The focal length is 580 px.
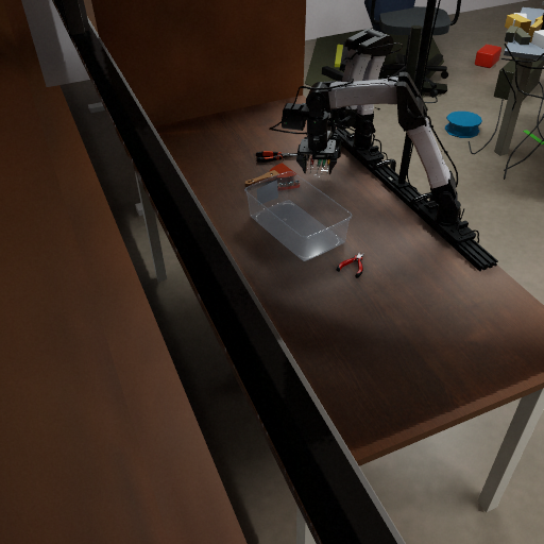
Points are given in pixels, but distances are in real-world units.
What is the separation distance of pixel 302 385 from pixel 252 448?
4.227ft

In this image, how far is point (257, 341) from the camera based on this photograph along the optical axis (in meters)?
0.90

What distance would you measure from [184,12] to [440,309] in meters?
1.41

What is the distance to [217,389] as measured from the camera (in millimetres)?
2235

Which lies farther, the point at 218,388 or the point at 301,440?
the point at 218,388

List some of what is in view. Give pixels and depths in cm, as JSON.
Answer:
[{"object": "clear plastic container", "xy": [298, 220], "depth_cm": 180.1}]

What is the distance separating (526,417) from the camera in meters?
1.52

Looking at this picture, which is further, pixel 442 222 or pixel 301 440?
pixel 442 222

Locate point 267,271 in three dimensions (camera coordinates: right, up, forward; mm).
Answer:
(-13, 2, 1625)

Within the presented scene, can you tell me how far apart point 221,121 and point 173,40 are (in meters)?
0.36

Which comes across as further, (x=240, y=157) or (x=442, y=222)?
(x=240, y=157)

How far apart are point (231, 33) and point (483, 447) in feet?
5.85

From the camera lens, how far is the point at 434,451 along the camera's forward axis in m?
2.01

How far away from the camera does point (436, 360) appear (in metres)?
1.37

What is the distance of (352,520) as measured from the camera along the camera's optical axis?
2.243 ft

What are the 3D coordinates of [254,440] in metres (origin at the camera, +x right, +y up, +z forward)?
(-0.063, -0.602, 2.060)

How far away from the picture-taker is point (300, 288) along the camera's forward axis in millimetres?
1568

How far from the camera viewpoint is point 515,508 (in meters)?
1.85
